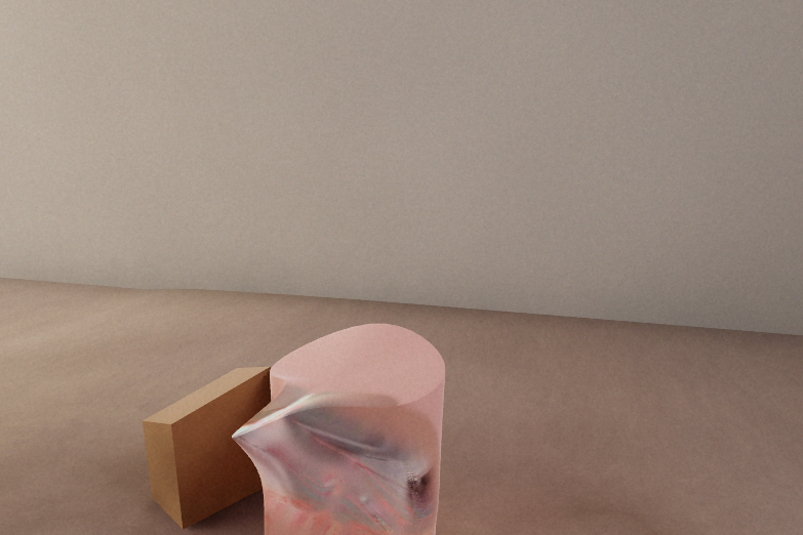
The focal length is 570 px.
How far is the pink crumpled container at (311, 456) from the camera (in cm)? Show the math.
Physical size ~ 29.2 cm
Edges: (254, 463), (440, 455)
Size in pixels = sqrt((440 - 254)**2 + (463 - 455)**2) = 186 px
Distance = focal length * physical size / size in pixels = 570 * 29.2 / 186 = 89.5 cm
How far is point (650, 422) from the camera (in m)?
1.55
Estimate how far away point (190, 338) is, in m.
2.06
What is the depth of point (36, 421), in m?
1.45
